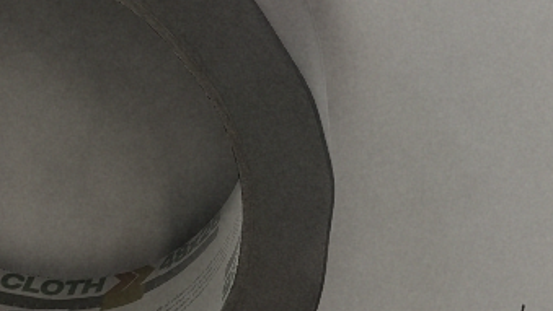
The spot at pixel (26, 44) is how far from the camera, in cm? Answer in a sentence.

The depth of the spot at pixel (26, 44) is 18.4 cm.

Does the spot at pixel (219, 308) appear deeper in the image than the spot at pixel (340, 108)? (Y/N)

N

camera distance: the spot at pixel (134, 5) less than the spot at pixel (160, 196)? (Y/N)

Y

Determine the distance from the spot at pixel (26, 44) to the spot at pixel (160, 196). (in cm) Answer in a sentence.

From the spot at pixel (26, 44) to the spot at pixel (160, 196) it is 3.9 cm.

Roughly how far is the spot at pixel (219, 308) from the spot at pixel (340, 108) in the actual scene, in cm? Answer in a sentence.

Between the spot at pixel (219, 308) and the spot at pixel (340, 108), the distance is 5.3 cm.

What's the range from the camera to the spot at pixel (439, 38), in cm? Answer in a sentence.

The photo places the spot at pixel (439, 38) at a depth of 18.2 cm.

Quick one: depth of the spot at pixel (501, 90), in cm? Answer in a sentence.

The estimated depth of the spot at pixel (501, 90) from the camera is 18.6 cm.

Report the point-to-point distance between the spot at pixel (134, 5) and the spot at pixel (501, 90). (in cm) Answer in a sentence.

The distance from the spot at pixel (134, 5) to the spot at pixel (501, 90) is 8.3 cm.

